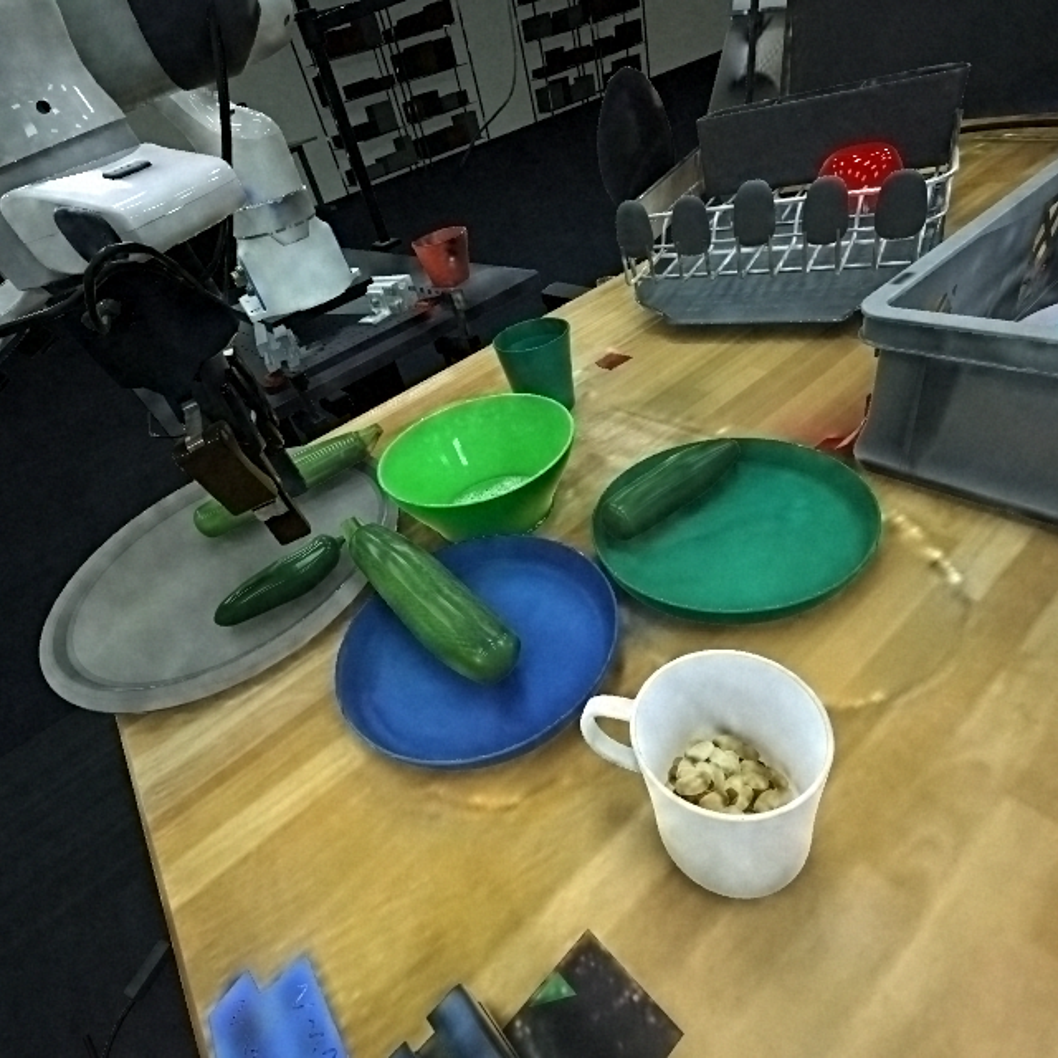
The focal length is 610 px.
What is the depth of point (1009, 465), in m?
0.370
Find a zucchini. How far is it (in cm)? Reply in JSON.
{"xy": [480, 653], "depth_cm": 34.8}
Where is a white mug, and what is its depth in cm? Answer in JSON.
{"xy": [723, 701], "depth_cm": 27.6}
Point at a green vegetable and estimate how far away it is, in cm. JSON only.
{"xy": [265, 586], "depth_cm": 46.6}
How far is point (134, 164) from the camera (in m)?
0.265
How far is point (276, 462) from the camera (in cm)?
42.5
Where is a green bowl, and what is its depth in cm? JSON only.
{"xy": [433, 463], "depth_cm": 53.7}
